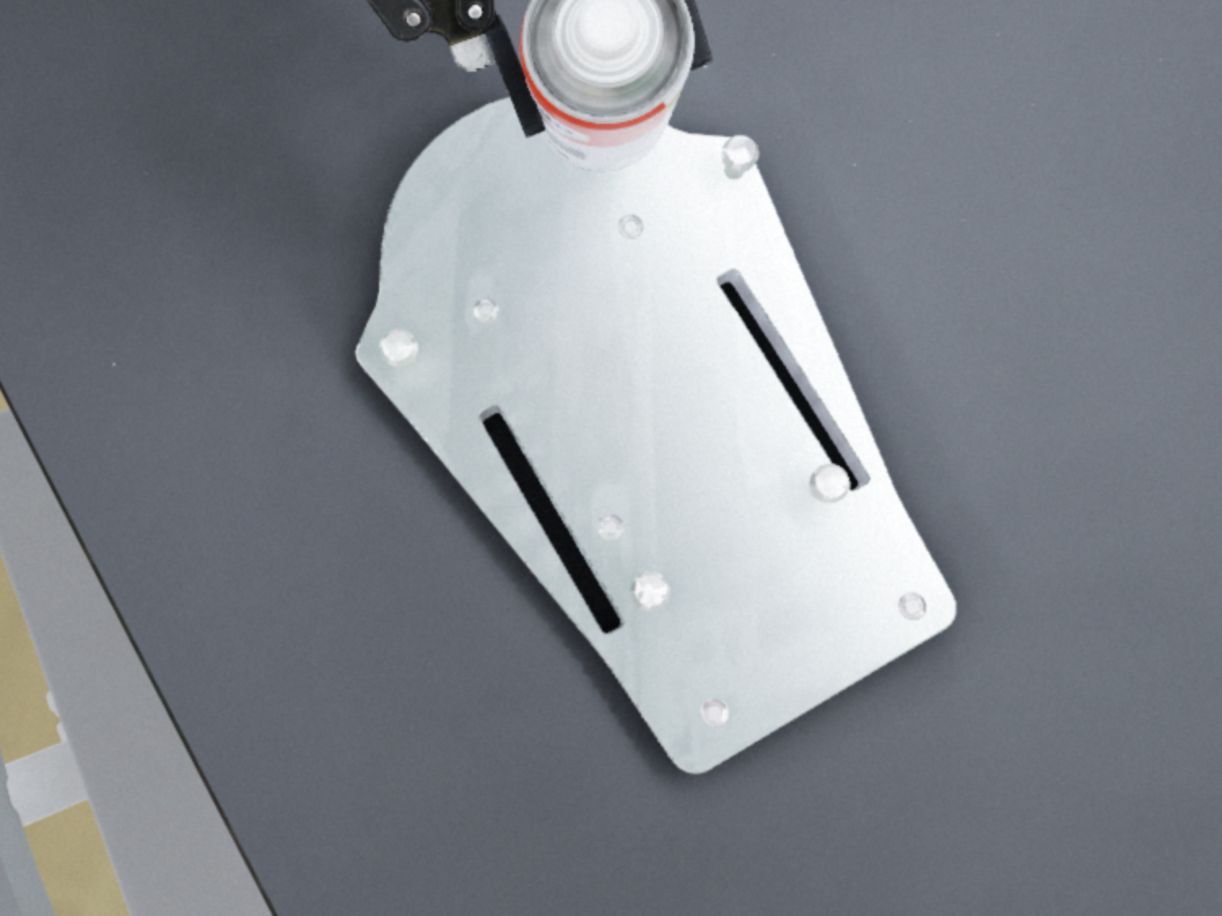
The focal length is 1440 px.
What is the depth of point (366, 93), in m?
0.640
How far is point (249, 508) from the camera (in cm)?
59.8
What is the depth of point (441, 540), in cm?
59.0
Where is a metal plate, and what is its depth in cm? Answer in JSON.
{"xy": [733, 630], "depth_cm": 55.4}
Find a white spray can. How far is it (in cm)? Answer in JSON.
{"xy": [588, 51], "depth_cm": 40.6}
